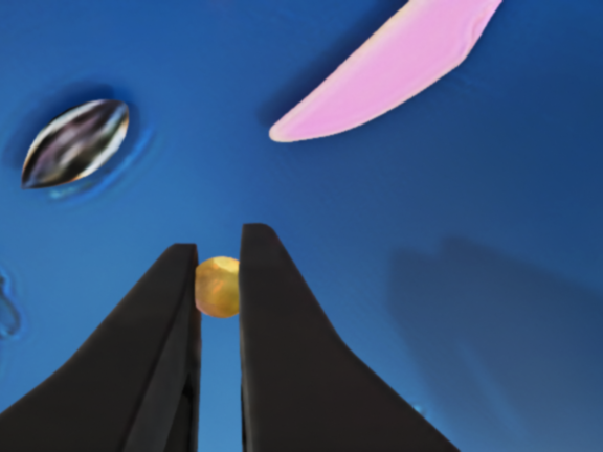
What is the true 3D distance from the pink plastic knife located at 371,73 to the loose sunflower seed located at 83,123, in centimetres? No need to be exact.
5

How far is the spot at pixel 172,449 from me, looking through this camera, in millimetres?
93

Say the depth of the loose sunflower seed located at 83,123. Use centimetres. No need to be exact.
14

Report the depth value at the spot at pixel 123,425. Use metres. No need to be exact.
0.06

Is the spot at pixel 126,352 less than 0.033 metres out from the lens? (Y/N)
N.

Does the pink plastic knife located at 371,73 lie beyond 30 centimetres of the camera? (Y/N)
N.

